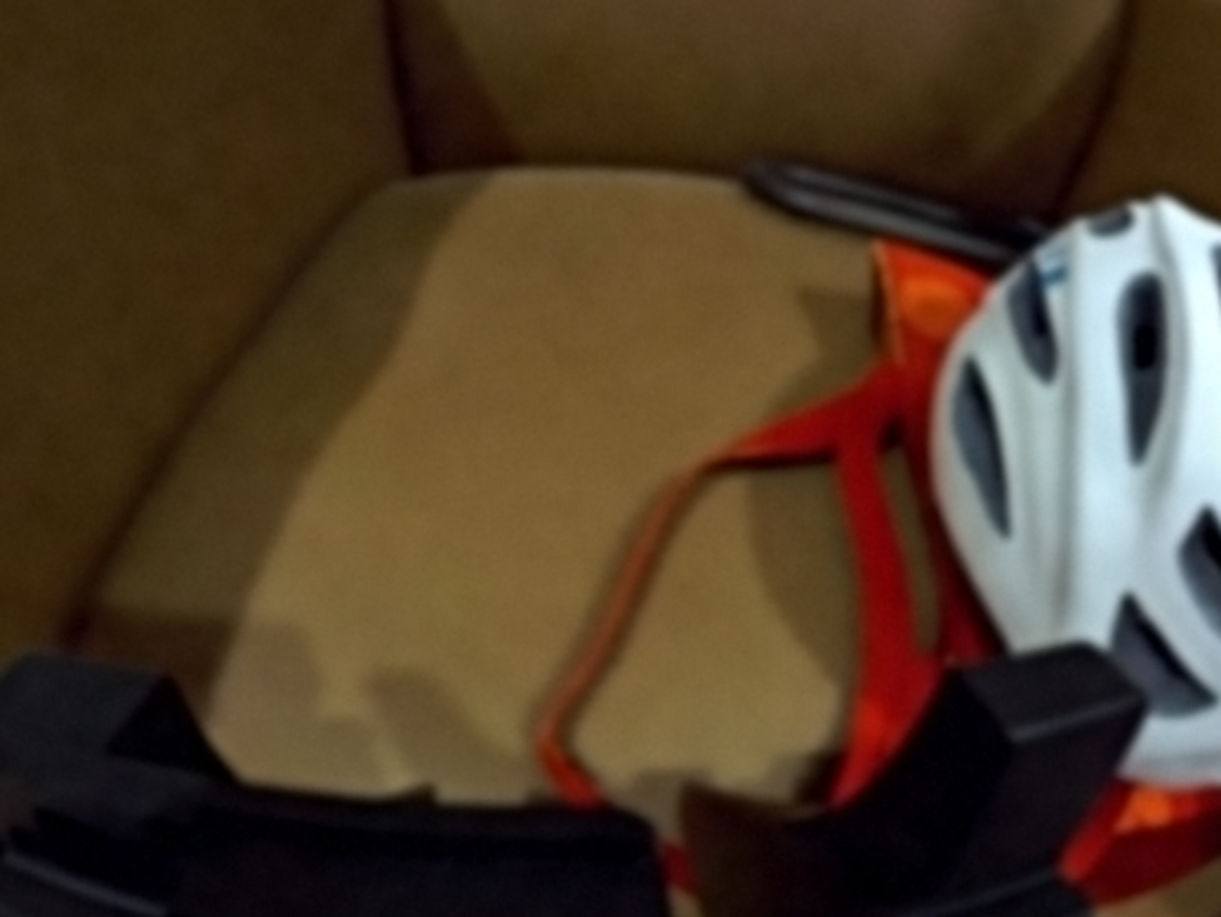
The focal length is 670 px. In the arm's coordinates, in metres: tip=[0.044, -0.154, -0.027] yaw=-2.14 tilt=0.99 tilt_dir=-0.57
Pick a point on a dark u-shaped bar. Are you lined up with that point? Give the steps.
Dark u-shaped bar: at (892, 222)
Spot straight below the gripper: (558, 816)
Error right in the picture ≈ 0.208 m
Error up in the picture ≈ 0.302 m
Picture right, in the arm's axes = (cos(yaw), sin(yaw)) = (cos(-2.14), sin(-2.14)) = (-0.539, -0.842)
Picture up, in the arm's axes = (-sin(yaw), cos(yaw)) = (0.842, -0.539)
Move = error right × picture right + error up × picture up = 0.208 × (-0.539, -0.842) + 0.302 × (0.842, -0.539) = (0.142, -0.338) m
Goal = tip + move = (0.044, -0.154) + (0.142, -0.338) = (0.186, -0.492) m
Length of the move = √(0.142² + (-0.338)²) = 0.367 m
Lined up (within 0.02 m)? 0.367 ≥ 0.02, so no
